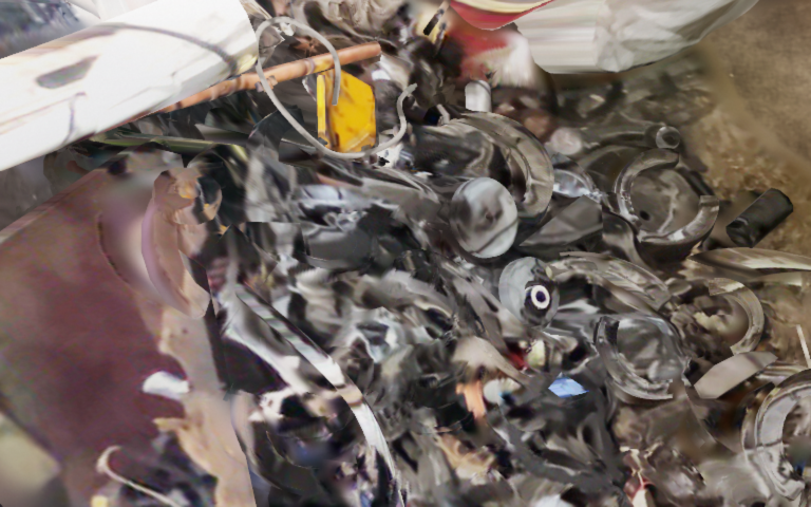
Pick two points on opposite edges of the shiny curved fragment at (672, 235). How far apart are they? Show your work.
Actual span ≈ 9.3 cm
Edges: (647, 250), (717, 211)
Span in the image = √((717 − 647)² + (250 − 211)²) = 80 px
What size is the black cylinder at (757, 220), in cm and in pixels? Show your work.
Actual span ≈ 7.6 cm
Edges: (733, 242), (786, 195)
Span in the image = √((786 − 733)² + (242 − 195)²) = 71 px
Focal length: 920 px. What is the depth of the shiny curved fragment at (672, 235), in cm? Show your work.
Depth = focal length × actual span / span in the image = 920 × 9.3 / 80 = 107.0 cm
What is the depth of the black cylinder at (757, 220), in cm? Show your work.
Depth = focal length × actual span / span in the image = 920 × 7.6 / 71 = 98.5 cm
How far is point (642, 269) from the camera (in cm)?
98.6
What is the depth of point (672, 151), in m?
1.089
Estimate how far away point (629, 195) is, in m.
1.061
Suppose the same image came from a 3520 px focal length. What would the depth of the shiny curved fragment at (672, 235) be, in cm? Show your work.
Depth = focal length × actual span / span in the image = 3520 × 9.3 / 80 = 409.2 cm
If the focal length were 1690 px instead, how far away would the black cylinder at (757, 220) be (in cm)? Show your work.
Depth = focal length × actual span / span in the image = 1690 × 7.6 / 71 = 180.9 cm
